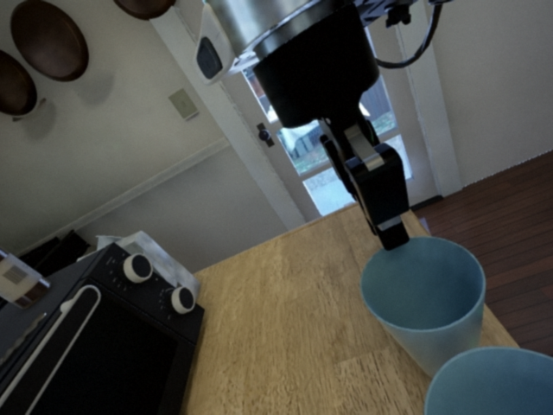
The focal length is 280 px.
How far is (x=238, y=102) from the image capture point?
1.382 m

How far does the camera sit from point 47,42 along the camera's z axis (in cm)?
118.5

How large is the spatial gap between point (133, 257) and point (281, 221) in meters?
1.384

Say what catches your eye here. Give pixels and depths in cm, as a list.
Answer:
- fork [13, 347]: 28.2 cm
- spice jar [25, 285]: 36.2 cm

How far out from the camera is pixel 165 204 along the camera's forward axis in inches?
65.86

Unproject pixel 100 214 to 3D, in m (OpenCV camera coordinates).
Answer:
(-1.062, 0.045, 1.696)

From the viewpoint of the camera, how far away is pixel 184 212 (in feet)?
5.593

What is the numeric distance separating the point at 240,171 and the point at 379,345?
4.407 feet

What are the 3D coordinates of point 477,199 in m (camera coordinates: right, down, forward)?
(1.114, -0.045, 1.534)

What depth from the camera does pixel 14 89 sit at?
1.288m

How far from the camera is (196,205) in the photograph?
1.680 meters

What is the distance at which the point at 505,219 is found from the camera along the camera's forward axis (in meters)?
1.358

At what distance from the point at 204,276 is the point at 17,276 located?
30.5cm

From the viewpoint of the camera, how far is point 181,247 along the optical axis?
185.1 cm

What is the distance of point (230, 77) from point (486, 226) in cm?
145.5

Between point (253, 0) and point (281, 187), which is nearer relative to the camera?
point (253, 0)

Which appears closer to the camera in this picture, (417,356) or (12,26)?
(417,356)
